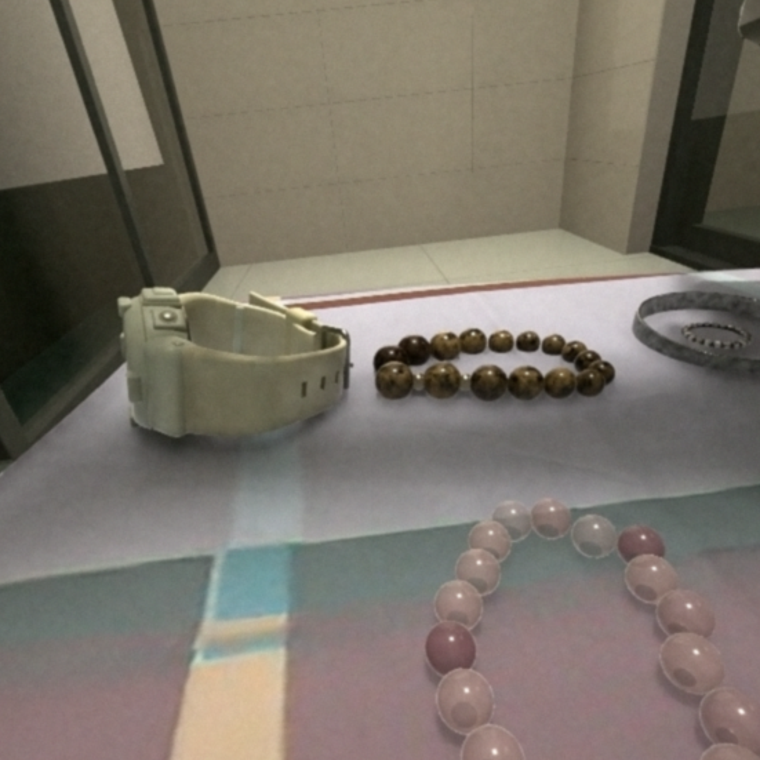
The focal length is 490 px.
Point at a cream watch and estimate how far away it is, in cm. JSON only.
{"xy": [243, 359], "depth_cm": 11.7}
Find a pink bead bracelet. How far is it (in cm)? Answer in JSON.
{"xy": [734, 755], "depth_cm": 5.6}
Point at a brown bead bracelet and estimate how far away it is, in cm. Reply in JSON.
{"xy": [591, 375], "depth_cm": 14.0}
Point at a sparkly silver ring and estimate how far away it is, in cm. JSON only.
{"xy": [746, 337], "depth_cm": 16.8}
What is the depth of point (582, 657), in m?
0.075
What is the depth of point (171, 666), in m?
0.077
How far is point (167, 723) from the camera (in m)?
0.070
